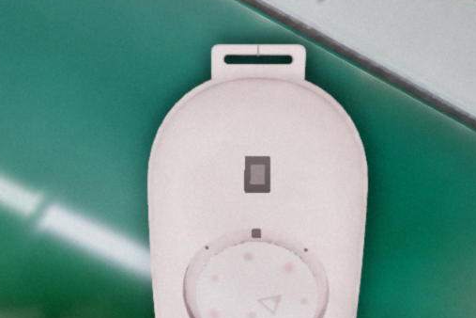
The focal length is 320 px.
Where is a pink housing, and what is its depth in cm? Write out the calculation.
Position in the image: (286, 151)
Opposite edges: (149, 229), (365, 229)
Span in pixels = 365 - 149 = 216 px
True span ≈ 9.1 cm
Distance from the camera = focal length * true span / span in pixels = 320 * 9.1 / 216 = 13.5 cm
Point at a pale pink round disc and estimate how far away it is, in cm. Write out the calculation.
Position in the image: (240, 284)
Opposite edges: (195, 294), (318, 294)
Span in pixels = 318 - 195 = 123 px
True span ≈ 5.0 cm
Distance from the camera = focal length * true span / span in pixels = 320 * 5.0 / 123 = 13.0 cm
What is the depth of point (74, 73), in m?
0.146
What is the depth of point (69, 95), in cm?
14.9
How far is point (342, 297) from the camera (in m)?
0.135
